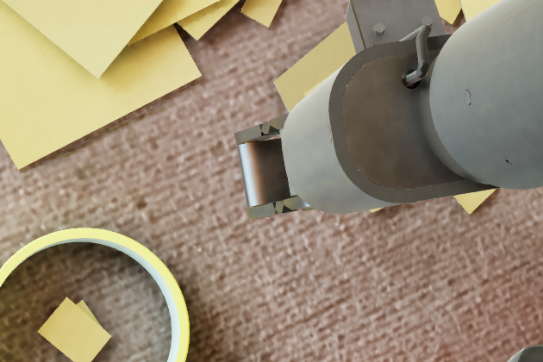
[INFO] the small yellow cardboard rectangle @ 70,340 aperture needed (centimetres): 2.4
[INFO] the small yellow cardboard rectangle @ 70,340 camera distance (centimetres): 61.8
